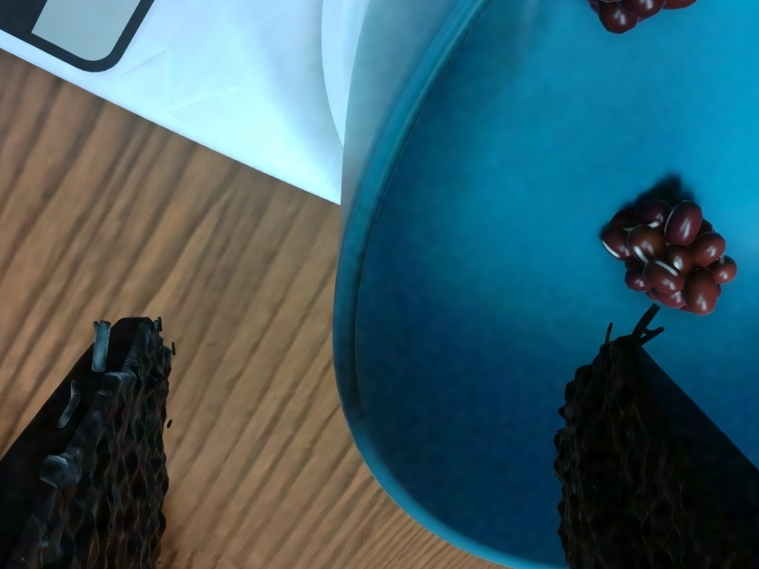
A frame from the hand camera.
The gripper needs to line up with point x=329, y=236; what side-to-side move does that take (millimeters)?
Best guess: 11 mm to the left.
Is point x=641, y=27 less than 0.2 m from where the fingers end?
yes
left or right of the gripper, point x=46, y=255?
That's left.
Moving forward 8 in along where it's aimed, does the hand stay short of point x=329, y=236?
no
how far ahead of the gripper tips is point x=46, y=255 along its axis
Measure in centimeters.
9.5 cm in the pointing direction.
